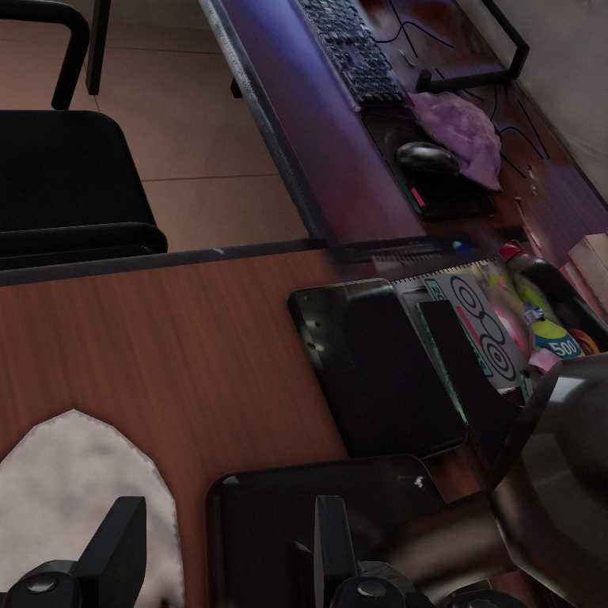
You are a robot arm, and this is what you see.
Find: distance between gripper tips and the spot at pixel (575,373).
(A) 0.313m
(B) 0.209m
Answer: (B) 0.209m
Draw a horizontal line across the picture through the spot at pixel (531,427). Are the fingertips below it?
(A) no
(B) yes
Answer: (B) yes
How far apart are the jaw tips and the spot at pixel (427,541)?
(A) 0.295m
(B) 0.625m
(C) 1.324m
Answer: (A) 0.295m
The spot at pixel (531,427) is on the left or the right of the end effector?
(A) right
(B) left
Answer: (A) right
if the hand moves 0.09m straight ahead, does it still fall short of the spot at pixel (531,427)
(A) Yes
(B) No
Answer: (A) Yes
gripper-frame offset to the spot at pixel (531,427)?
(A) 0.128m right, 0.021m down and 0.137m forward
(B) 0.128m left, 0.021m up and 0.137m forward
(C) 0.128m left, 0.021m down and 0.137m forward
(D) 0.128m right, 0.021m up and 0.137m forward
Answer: (A) 0.128m right, 0.021m down and 0.137m forward
